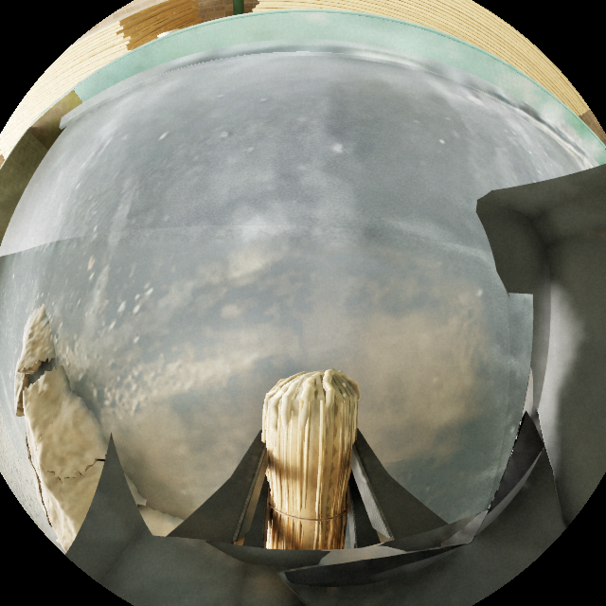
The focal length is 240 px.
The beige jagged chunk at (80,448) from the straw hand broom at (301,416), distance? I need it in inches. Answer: 7.5 inches.
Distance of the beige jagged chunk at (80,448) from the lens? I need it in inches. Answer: 4.0 inches.
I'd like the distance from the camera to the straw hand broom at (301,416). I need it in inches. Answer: 2.9 inches.
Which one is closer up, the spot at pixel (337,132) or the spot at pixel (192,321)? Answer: The spot at pixel (192,321).
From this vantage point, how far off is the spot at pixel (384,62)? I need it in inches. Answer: 8.5 inches.
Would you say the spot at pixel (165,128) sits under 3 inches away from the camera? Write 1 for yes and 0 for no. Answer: 0
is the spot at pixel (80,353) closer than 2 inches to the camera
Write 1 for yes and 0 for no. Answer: 0
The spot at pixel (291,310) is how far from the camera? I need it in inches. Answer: 5.5 inches.
